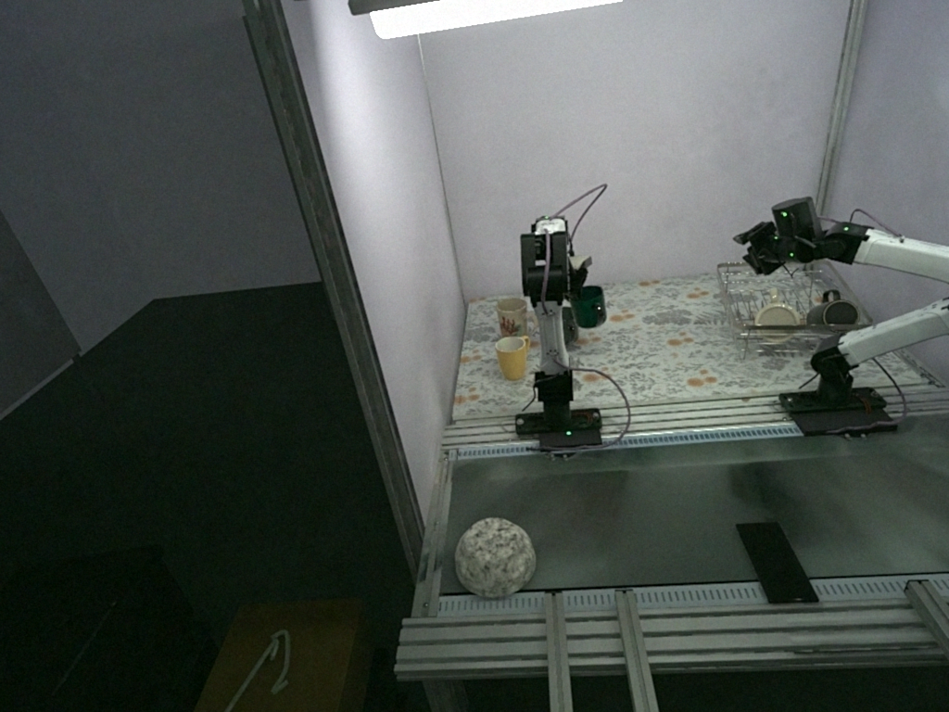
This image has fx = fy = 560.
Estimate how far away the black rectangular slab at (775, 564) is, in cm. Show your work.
Real size ≈ 15.7 cm
Endpoints: (754, 522), (795, 603)
Size in the image = √((795 - 754)² + (603 - 522)²) = 91 px
Depth = focal length · real size / size in the image = 560 · 15.7 / 91 = 96.6 cm
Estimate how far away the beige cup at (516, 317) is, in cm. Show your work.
Real size ≈ 10.6 cm
Endpoints: (498, 321), (533, 314)
Size in the image = √((533 - 498)² + (321 - 314)²) = 36 px
Depth = focal length · real size / size in the image = 560 · 10.6 / 36 = 164.9 cm
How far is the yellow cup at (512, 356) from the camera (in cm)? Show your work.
Real size ≈ 12.3 cm
Endpoints: (512, 336), (514, 381)
Size in the image = √((514 - 512)² + (381 - 336)²) = 45 px
Depth = focal length · real size / size in the image = 560 · 12.3 / 45 = 153.1 cm
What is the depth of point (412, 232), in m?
1.26
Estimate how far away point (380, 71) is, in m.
1.10
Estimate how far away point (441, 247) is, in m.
1.64
